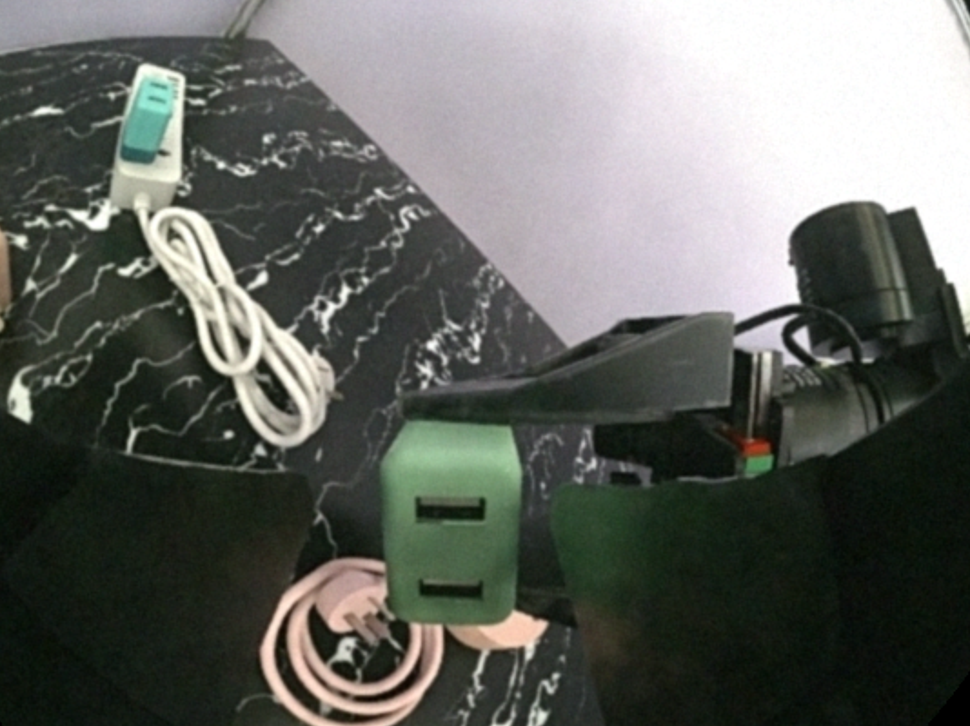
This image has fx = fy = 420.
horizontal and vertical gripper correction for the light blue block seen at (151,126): 7 in to the left and 4 in up
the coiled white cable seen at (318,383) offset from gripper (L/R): 3 in to the left
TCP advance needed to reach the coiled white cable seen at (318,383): 5 in
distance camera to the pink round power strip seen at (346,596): 7 in
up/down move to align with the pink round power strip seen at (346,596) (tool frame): 5 in down
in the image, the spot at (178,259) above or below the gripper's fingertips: Above
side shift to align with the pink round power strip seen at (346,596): 2 in to the left
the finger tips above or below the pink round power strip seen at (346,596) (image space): Above
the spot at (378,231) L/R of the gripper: Left
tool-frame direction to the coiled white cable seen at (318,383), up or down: Down
